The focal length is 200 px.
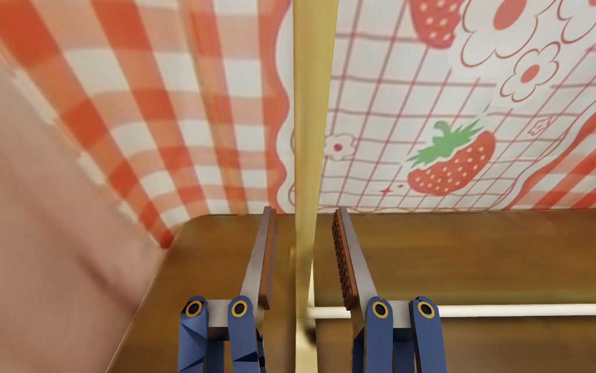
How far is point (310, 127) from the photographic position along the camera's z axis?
0.078 meters

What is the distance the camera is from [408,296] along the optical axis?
275 mm

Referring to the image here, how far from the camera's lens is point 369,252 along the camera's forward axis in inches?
12.86

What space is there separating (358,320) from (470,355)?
0.260m

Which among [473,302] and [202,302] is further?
[473,302]

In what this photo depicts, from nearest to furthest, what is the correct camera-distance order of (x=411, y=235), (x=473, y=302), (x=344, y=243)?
(x=344, y=243) < (x=473, y=302) < (x=411, y=235)

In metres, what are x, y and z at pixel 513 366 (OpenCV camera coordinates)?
(0.240, 0.201, 0.220)

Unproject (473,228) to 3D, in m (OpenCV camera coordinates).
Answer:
(0.323, 0.078, 0.363)

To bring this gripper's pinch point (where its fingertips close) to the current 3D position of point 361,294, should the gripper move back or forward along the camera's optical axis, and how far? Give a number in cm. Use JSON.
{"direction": "back", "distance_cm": 4.8}

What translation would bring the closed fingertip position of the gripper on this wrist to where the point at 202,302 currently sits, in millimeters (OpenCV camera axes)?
(-44, 26, -54)

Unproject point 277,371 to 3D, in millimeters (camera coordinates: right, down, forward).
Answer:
(-22, 204, 217)

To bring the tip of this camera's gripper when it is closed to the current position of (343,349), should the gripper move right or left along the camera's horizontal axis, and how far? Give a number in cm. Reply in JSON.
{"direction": "right", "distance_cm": 4.9}

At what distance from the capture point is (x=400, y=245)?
33.7cm

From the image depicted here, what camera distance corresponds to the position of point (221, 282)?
0.291 metres

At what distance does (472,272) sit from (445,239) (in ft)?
0.196

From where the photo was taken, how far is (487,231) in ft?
1.173

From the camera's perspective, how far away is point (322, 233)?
1.165 feet

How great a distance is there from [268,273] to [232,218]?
30.8 centimetres

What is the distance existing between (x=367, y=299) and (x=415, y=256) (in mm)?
293

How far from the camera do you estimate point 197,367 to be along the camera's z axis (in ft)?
0.216

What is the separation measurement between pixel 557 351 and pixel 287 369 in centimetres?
31.4

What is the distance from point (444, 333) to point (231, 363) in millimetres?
257

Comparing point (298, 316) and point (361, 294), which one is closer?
point (361, 294)

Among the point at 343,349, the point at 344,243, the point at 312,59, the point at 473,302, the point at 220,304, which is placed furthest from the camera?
the point at 473,302

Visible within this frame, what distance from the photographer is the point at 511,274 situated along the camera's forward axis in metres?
0.299

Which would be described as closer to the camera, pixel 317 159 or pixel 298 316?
pixel 317 159

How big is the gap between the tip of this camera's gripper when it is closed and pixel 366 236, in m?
0.255
